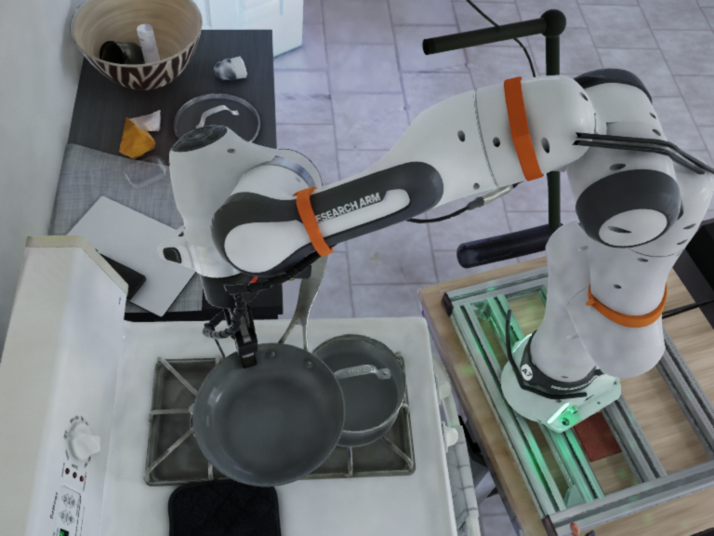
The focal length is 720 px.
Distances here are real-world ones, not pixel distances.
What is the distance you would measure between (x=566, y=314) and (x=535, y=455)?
316 millimetres

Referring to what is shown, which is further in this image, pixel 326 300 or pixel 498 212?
pixel 498 212

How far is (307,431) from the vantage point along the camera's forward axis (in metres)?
1.013

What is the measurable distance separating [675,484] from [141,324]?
39.71 inches

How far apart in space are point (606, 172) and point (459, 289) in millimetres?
748

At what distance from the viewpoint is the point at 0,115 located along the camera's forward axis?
1.327 metres

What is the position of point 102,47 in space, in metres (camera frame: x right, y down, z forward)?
(-0.629, -0.544, 1.773)

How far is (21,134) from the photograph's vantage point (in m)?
1.435

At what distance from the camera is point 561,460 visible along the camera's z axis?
51.63 inches

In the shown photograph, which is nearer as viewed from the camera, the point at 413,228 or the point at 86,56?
the point at 86,56

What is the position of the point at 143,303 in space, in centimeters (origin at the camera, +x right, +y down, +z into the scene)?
(-44.7, 7.5, 150.0)

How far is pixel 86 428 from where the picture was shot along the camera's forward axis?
97.5 centimetres

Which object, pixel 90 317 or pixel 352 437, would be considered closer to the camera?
pixel 90 317

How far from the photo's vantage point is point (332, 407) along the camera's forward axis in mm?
1020

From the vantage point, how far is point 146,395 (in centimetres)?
123.0

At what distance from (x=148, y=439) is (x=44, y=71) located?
2.904ft

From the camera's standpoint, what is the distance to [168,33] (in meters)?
1.883
